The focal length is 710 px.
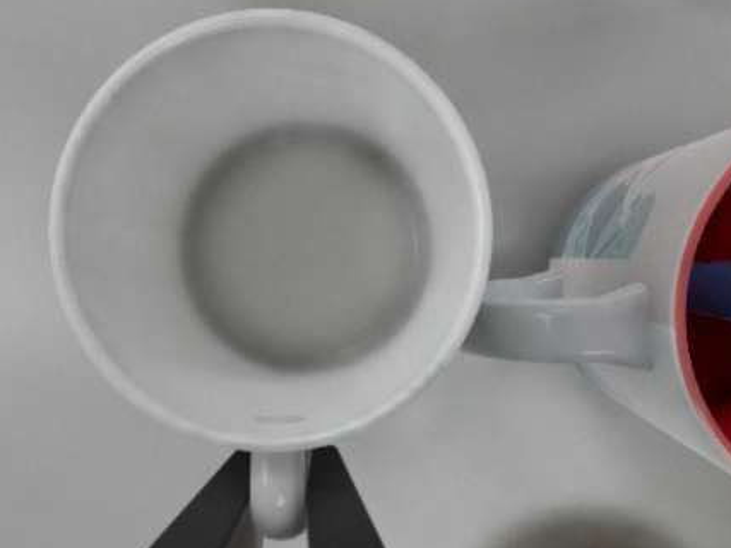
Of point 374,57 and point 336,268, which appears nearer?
point 374,57

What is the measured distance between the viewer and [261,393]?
4.90 inches

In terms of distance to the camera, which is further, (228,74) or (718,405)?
(718,405)

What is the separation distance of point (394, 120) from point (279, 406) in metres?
0.052

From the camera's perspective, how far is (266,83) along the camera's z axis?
0.121m

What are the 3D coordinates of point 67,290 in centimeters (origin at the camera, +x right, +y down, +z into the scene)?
(-3.9, 0.2, 9.4)

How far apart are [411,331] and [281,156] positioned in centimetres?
4.7

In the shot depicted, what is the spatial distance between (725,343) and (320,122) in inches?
5.88

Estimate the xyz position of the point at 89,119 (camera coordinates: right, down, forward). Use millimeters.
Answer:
(-36, -20, 94)

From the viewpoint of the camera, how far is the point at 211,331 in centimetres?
14.6

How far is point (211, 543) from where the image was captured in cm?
9.2

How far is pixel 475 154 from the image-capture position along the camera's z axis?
0.307 ft

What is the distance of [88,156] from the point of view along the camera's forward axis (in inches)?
3.80

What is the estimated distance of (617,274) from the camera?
15.8 centimetres

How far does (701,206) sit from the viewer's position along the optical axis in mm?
128
